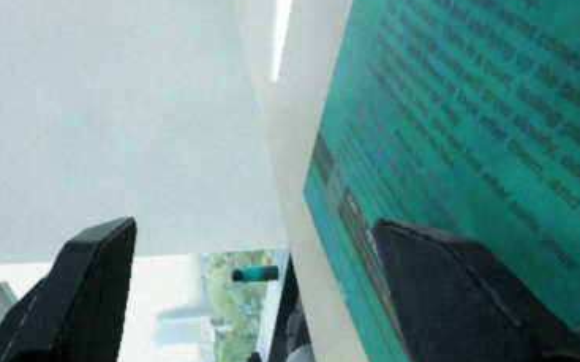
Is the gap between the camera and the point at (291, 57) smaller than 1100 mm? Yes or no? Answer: yes
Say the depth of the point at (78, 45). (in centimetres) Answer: 102.0 cm
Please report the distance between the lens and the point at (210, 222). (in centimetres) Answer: 170.5 cm
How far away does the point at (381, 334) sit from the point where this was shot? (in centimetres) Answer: 20.6 cm
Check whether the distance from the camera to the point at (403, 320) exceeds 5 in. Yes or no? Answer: no
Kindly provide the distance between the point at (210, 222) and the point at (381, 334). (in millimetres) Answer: 1565 mm
